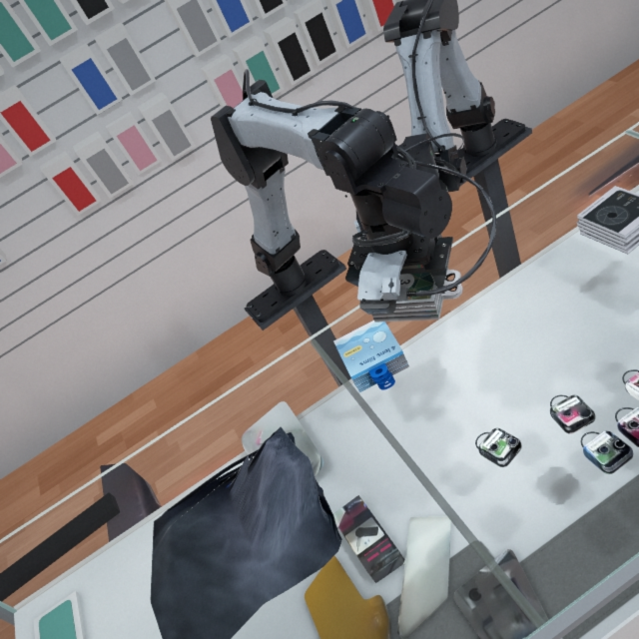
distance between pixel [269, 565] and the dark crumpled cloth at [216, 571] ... 8 cm
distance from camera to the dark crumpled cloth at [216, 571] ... 85 cm
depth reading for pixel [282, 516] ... 84 cm
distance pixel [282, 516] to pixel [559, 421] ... 39 cm
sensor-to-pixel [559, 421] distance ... 83 cm
